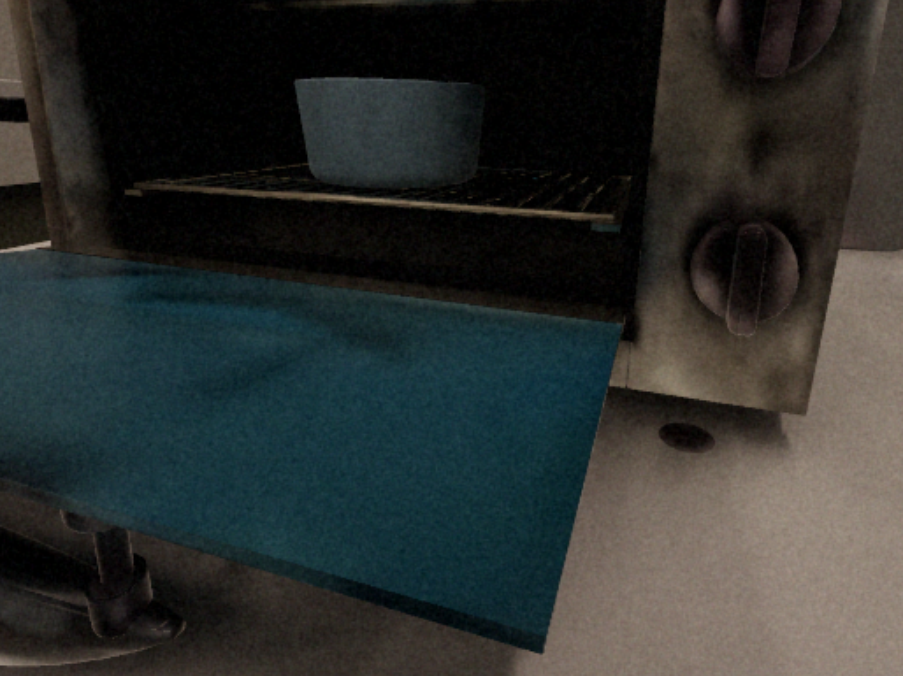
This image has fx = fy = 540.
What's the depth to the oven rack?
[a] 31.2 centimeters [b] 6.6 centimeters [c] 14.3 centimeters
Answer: [a]
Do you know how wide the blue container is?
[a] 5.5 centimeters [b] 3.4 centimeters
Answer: [a]
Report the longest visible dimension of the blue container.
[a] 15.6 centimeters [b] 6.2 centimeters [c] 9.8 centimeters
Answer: [c]
